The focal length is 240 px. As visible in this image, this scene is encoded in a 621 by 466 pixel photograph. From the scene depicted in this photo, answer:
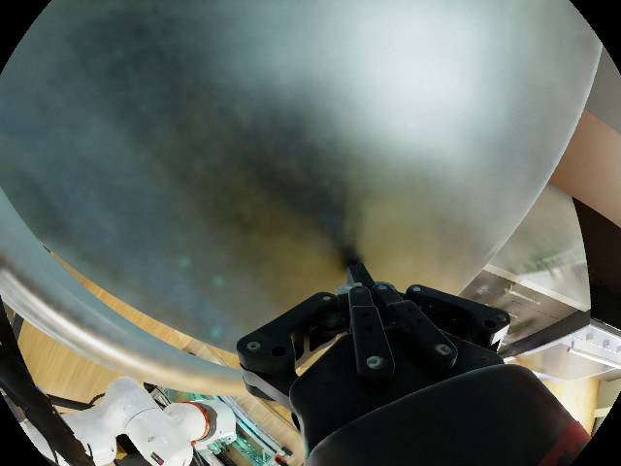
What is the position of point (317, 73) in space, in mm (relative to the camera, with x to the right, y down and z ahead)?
(2, -48, 62)

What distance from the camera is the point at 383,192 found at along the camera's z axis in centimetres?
11.3

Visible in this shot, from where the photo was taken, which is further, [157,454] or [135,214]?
[157,454]

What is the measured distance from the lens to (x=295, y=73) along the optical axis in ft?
0.20

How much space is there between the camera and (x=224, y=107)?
6.3 centimetres

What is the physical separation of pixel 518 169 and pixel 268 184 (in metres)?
0.19

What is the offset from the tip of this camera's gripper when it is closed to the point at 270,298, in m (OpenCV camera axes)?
(-0.061, 0.016, 0.001)

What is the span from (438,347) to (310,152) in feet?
0.27

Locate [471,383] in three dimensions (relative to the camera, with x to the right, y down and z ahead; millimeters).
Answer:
(31, 29, 32)

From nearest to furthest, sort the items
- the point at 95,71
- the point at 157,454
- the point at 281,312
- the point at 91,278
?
1. the point at 95,71
2. the point at 91,278
3. the point at 281,312
4. the point at 157,454

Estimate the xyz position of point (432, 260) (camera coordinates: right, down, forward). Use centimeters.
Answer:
(11.8, 2.7, 21.1)

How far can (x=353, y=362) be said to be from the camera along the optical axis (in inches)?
2.92

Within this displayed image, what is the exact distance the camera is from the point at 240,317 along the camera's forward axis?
187mm

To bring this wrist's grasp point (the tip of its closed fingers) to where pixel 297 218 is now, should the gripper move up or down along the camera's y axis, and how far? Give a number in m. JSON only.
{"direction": "up", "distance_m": 0.038}

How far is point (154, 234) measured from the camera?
0.09 m

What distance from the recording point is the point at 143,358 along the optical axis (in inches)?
3.61

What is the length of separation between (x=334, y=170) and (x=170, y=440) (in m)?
0.52

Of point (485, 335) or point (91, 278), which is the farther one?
point (91, 278)

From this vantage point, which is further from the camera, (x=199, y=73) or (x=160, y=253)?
(x=160, y=253)

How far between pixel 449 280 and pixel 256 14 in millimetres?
364

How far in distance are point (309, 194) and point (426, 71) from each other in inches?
2.75

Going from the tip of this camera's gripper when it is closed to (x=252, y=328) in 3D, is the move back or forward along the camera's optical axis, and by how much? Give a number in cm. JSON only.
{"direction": "forward", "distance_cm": 4.7}

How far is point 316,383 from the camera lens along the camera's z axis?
6.5 centimetres

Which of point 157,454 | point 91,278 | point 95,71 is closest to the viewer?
point 95,71

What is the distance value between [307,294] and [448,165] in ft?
0.44

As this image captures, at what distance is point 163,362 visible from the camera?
0.349ft

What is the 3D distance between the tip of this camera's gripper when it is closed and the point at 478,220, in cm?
12.9
